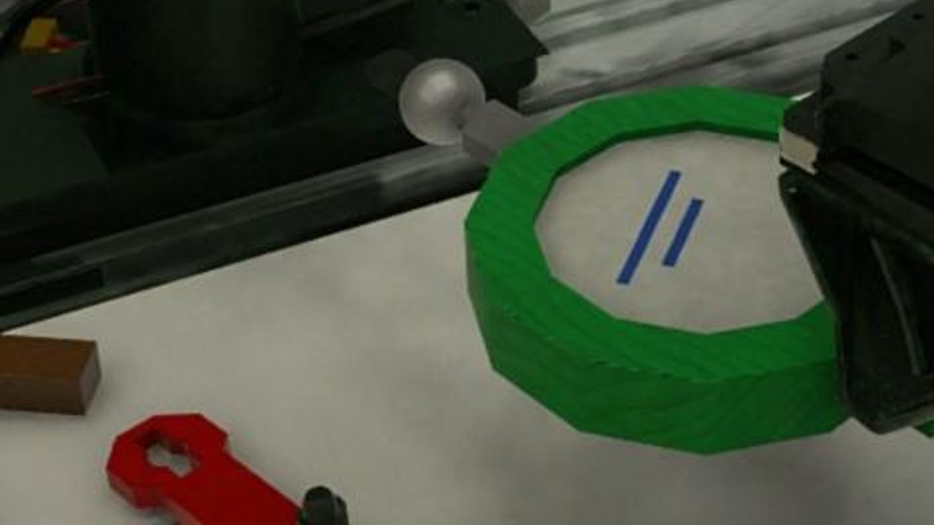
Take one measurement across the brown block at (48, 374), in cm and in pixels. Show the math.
Physical span ≈ 2.0 cm
Endpoints: (46, 412), (52, 337)
Span in pixels = √((52 − 46)² + (412 − 337)²) = 75 px
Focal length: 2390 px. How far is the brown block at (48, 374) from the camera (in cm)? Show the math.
Depth = focal length × physical span ÷ span in pixels = 2390 × 2.0 ÷ 75 = 63.7 cm
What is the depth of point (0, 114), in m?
0.706
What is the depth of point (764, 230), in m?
0.553
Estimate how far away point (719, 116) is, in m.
0.584
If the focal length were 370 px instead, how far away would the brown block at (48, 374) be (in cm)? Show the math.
Depth = focal length × physical span ÷ span in pixels = 370 × 2.0 ÷ 75 = 9.9 cm
